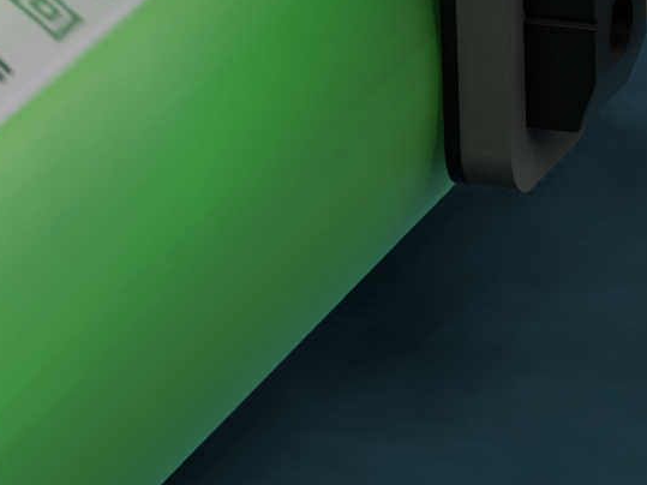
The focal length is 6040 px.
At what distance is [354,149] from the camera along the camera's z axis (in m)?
0.538

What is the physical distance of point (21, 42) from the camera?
19.58 inches

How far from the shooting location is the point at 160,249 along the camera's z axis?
50.1cm

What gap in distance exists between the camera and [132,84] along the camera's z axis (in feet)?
1.656

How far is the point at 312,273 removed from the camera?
1.755ft

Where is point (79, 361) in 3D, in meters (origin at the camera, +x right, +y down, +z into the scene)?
(-0.020, 0.010, 0.488)

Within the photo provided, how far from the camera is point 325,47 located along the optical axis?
0.533 meters

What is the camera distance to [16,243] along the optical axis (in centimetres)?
48.2

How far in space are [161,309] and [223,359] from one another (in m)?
0.018

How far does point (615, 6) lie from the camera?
56.2 cm

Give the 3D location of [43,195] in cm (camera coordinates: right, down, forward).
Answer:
(-2.3, -0.4, 48.8)

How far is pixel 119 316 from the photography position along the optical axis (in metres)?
0.494

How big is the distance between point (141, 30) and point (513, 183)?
5.9 cm

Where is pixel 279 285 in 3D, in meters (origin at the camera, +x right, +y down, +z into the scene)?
(-0.004, 0.004, 0.526)

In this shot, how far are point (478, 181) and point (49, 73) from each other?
73 millimetres
